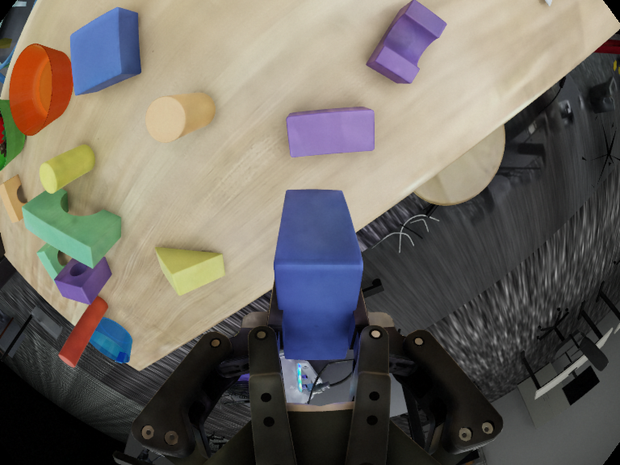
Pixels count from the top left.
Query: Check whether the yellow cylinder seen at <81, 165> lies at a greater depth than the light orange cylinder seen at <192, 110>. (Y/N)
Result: Y
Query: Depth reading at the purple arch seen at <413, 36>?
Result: around 175 mm
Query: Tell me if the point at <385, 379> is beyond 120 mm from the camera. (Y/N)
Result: N
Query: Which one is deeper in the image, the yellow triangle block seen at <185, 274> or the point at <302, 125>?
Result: the yellow triangle block seen at <185, 274>
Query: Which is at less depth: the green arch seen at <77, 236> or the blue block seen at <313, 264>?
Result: the blue block
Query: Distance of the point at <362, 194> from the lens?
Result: around 286 mm
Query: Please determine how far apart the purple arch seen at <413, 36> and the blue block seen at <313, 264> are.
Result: around 226 mm
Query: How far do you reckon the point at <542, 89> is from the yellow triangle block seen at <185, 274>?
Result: around 525 mm
